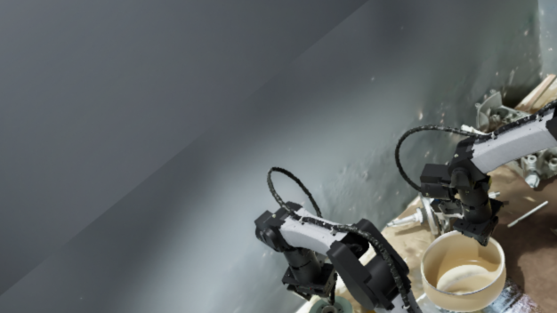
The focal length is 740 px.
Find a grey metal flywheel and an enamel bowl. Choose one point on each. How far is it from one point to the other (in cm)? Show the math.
Grey metal flywheel: pixel (324, 312), depth ≈ 164.5 cm
Enamel bowl: pixel (457, 284), depth ≈ 161.9 cm
Offset in the image plane ≈ 29.7 cm
Depth offset = 164.5 − 161.9 = 2.6 cm
Total distance = √(offset in the image plane² + depth offset²) = √(29.7² + 2.6²) = 29.8 cm
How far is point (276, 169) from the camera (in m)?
1.46
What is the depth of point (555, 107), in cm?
128.8
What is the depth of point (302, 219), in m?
1.33
